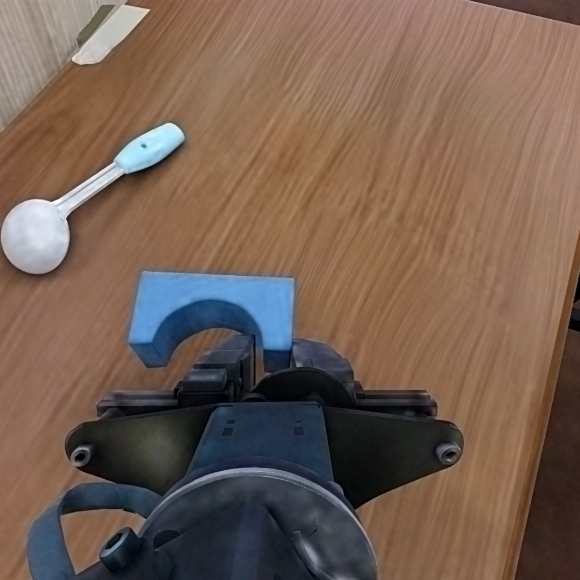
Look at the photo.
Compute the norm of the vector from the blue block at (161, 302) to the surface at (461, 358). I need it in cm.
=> That's roughly 14.8 cm.
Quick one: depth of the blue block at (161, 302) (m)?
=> It's 0.175 m away.
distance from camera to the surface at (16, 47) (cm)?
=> 28.3 cm.
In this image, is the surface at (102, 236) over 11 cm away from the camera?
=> Yes.
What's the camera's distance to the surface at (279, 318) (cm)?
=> I'd say 17.1 cm.
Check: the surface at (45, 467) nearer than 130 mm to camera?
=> No.
